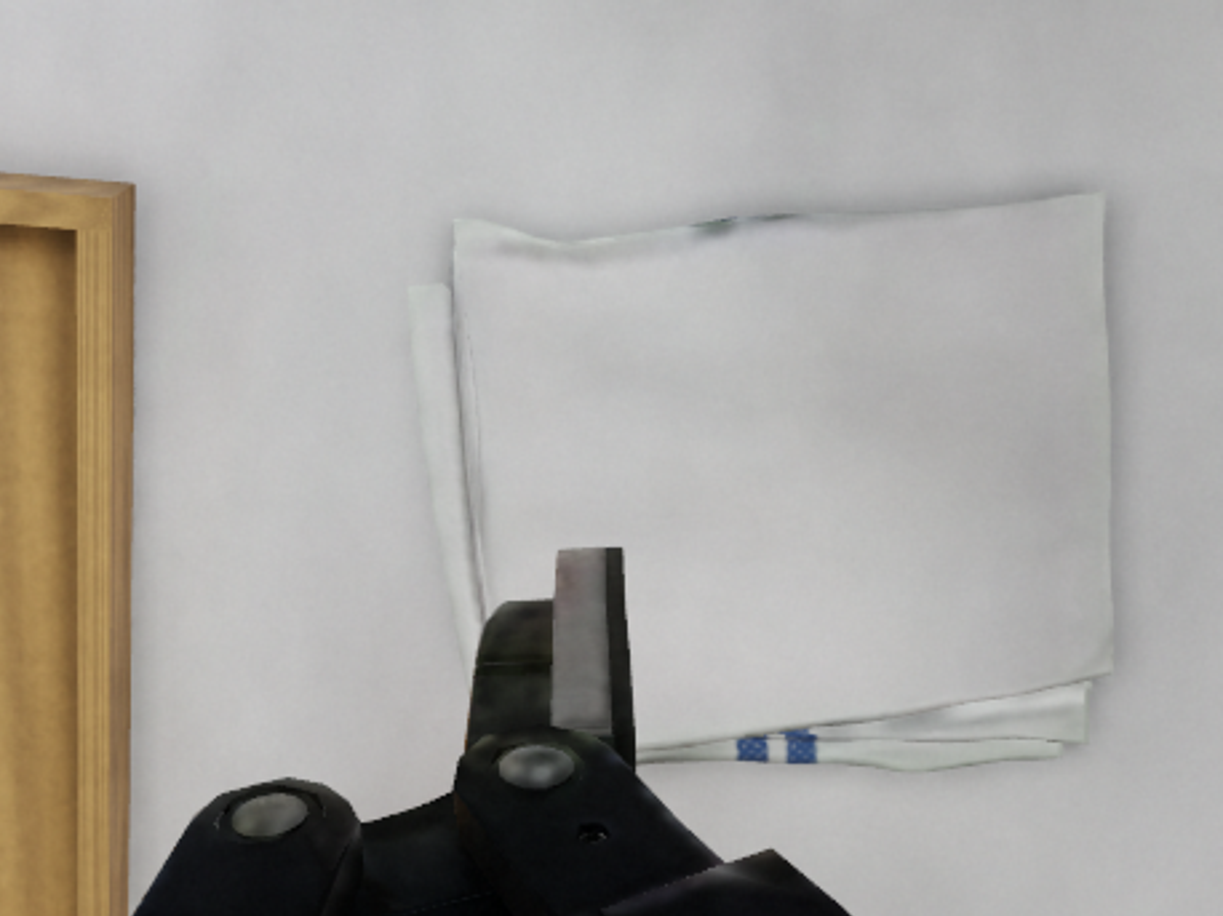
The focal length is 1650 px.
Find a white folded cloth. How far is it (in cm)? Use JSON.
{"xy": [839, 540], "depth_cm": 43.1}
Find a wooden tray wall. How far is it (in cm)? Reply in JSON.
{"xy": [113, 436], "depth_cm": 40.2}
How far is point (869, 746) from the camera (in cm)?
45.1
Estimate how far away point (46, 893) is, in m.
0.46
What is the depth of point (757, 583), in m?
0.43
